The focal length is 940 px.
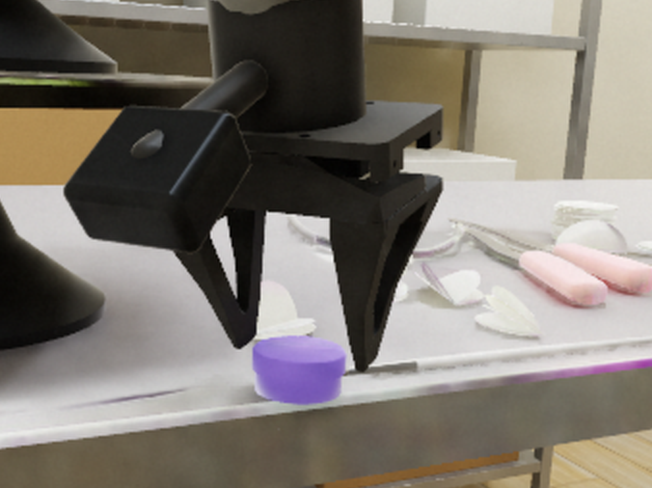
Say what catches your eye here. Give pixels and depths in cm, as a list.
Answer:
- pink handled knife (643, 276): 62.9 cm

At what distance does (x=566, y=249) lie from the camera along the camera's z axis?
71.3 cm

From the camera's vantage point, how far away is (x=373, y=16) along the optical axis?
1709 mm

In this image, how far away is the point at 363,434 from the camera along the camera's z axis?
412 mm

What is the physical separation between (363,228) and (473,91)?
1.985 m

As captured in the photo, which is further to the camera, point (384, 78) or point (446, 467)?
point (384, 78)

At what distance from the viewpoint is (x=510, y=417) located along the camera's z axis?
1.473ft

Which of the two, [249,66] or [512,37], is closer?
[249,66]

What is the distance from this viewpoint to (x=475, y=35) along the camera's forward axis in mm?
1769

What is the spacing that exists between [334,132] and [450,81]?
6.508ft

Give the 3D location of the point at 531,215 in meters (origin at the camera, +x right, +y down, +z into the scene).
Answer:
(0.213, -0.030, 0.981)

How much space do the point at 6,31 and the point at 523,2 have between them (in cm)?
154.9

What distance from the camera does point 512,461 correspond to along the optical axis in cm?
203.9

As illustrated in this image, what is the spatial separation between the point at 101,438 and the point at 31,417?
1.11 inches

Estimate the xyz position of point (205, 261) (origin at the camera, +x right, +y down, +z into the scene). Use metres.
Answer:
(-0.048, 0.007, 0.369)

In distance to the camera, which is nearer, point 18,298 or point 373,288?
point 373,288

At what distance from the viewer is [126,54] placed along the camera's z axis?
6.219 ft

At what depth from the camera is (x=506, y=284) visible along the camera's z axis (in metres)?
0.641
